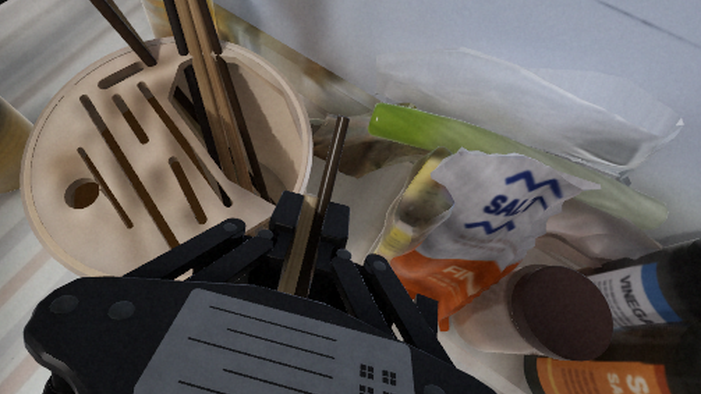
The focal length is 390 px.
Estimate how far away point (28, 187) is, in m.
0.195
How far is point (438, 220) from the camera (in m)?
0.255
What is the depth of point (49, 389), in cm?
7.9
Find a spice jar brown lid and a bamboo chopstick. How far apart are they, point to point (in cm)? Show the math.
Spice jar brown lid: pixel (512, 308), depth ≈ 26.3 cm
Bamboo chopstick: pixel (230, 127), depth ≈ 26.3 cm
Gap in the image plane ≈ 22.6 cm
Depth gap = 26.3 - 26.3 = 0.0 cm
Distance = sqrt(gap in the image plane^2 + depth gap^2) = sqrt(22.6^2 + 0.0^2) = 22.6 cm
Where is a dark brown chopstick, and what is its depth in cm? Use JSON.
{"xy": [206, 16], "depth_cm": 22.3}
